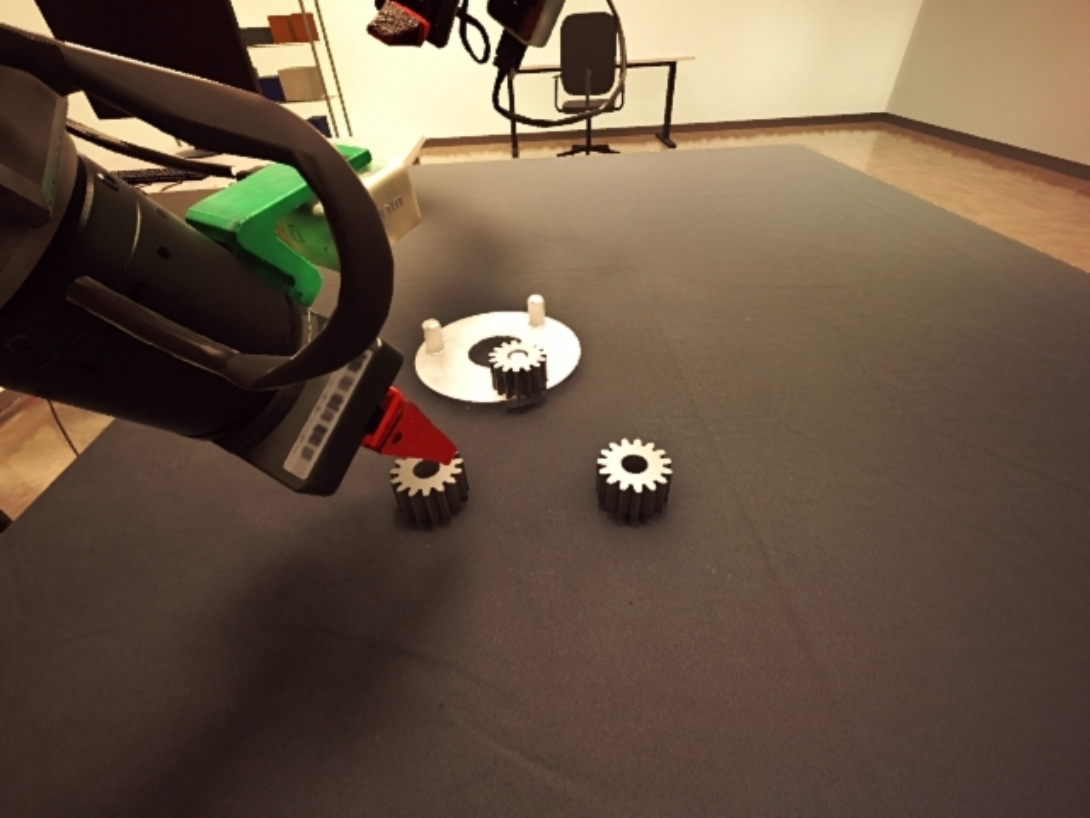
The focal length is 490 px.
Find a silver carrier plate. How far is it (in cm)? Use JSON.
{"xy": [467, 379], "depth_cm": 37.9}
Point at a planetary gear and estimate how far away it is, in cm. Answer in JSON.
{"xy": [443, 489], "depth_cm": 26.8}
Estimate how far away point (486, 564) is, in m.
0.26
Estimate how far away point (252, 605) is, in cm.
24.7
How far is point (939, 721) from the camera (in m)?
0.20
